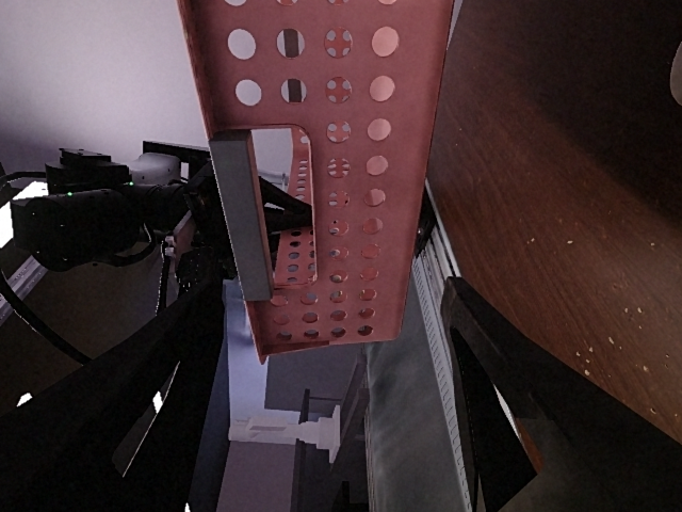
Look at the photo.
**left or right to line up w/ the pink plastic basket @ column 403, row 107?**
For the pink plastic basket @ column 403, row 107, it's right.

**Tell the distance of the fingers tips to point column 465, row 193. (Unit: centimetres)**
Roughly 45.0 centimetres.

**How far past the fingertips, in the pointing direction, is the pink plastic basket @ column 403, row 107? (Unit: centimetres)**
I'd say 5.6 centimetres.

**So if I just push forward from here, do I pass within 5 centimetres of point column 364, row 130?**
yes

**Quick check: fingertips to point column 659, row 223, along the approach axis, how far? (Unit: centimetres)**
10.6 centimetres along the approach axis.

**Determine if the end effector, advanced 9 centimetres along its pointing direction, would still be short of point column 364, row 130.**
no

